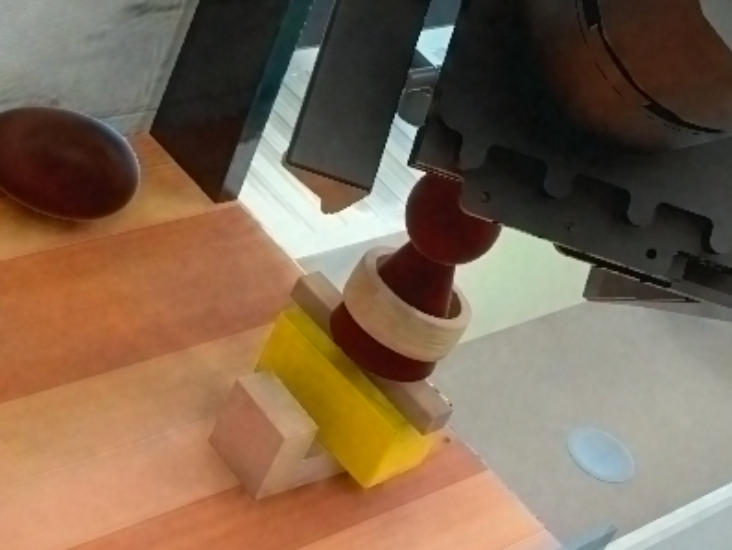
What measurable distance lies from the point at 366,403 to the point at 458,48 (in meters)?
0.228

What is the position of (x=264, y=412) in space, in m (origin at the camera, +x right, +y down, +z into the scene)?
(-0.033, 0.044, 0.616)

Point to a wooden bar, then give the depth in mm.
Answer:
(428,403), 613 mm

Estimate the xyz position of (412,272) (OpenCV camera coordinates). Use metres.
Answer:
(0.015, -0.001, 0.602)

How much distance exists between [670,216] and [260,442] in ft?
0.754

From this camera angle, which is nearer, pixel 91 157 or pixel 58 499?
pixel 58 499

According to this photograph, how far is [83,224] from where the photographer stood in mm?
704

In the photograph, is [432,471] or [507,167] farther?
[432,471]

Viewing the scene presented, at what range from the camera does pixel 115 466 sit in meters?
0.616

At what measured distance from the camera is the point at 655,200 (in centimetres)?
41.9

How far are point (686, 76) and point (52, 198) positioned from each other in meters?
0.382

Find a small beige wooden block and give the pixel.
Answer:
(259, 454)

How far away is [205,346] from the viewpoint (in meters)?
0.678

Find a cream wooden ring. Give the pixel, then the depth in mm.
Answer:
[375,309], 602 mm

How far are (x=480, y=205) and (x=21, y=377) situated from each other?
26.0cm

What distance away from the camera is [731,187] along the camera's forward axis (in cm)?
42.2

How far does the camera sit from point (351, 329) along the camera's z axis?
612 millimetres

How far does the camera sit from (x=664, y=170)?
41.9cm

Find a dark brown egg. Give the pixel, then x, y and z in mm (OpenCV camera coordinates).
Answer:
(41, 146), at (-114, -45, 674)

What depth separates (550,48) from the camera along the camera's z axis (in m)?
0.390

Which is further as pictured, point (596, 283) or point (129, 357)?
point (129, 357)
